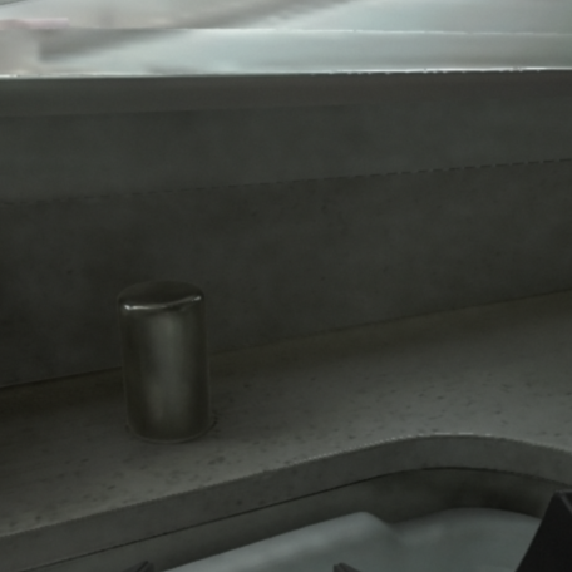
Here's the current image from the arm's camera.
1. What depth would a depth sensor at the camera report for the metal air gap cap @ x=166, y=316 in centimeters?
27.8cm.
2. What's the camera depth reading for the point at x=531, y=429 in centimeters?
About 31.5cm from the camera.
3. From where the camera stands, is the point at x=124, y=343 or the point at x=455, y=375 closer?
The point at x=124, y=343 is in front.
4. So is the point at x=394, y=556 further from the camera than 20cm, would you say?
Yes
5. how far away is the point at x=351, y=518 from the camera in this shot
Measure in centimeters.
28.6cm.
